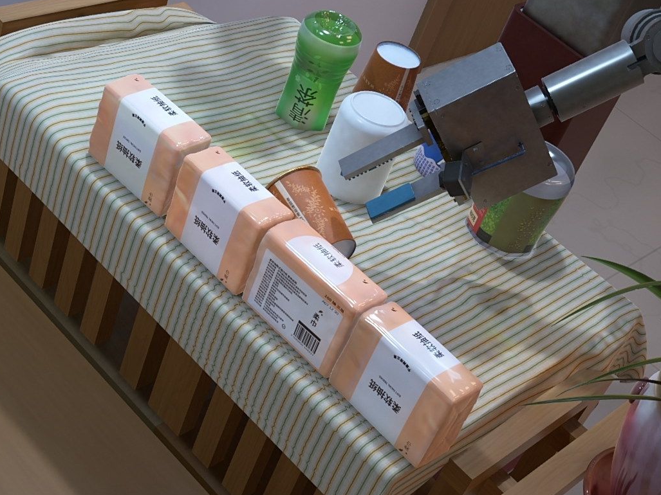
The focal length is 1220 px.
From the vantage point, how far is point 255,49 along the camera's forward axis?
4.666ft

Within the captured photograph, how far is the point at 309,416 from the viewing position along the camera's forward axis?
1.052 metres

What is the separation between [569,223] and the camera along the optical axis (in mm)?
2794

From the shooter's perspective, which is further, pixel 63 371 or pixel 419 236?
pixel 63 371

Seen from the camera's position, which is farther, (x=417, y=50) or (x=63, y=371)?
(x=417, y=50)

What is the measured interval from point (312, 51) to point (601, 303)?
40.2 centimetres

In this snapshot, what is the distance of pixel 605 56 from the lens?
1.088 m

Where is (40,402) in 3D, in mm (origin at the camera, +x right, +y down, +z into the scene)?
(-319, 170, 1342)

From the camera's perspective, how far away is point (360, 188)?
1261 mm

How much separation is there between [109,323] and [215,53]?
33.4 cm

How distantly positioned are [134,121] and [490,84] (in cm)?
33.0

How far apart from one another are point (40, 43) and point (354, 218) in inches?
15.64

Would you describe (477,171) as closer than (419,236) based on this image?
Yes

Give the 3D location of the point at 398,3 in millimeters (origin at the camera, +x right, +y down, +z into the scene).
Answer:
(158, -566, 2837)

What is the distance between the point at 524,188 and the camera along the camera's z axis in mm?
1155

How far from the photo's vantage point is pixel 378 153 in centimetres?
110.7

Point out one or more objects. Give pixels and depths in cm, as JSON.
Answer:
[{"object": "orange tissue pack", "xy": [403, 389], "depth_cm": 100.2}, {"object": "green plastic bottle", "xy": [327, 56], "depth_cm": 128.3}]

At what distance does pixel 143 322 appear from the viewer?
1.335m
